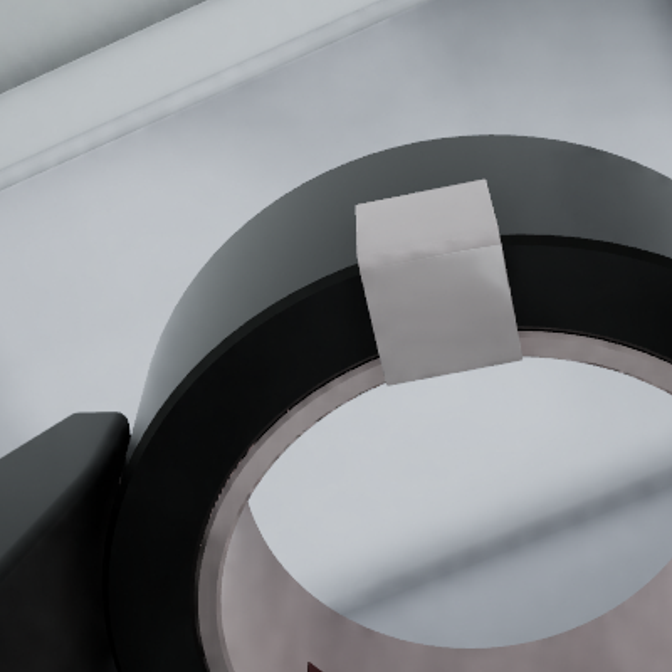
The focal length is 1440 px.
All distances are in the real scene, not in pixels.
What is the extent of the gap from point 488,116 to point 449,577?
7.9 centimetres

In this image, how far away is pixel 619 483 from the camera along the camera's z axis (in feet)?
0.787

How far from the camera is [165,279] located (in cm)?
22.2

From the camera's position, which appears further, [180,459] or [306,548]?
[306,548]

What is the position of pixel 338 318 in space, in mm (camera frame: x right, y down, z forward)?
(0, -1, 88)

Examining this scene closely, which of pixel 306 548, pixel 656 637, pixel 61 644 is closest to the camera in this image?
pixel 61 644

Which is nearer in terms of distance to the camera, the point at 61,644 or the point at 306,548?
the point at 61,644

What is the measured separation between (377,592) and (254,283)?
0.525ft

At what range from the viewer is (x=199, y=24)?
0.618 feet

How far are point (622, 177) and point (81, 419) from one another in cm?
4.3

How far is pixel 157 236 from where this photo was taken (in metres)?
0.219

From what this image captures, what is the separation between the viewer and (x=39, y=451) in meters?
0.099

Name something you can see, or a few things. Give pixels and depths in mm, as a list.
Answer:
- black tape roll (644, 283): 87 mm

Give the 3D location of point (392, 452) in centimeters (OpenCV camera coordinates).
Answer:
(0.9, 1.9, 23.6)

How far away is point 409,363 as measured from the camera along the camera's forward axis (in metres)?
0.089

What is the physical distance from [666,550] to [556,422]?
2.6 centimetres

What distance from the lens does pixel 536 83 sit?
8.27 inches

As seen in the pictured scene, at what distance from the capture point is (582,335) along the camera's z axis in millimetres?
89
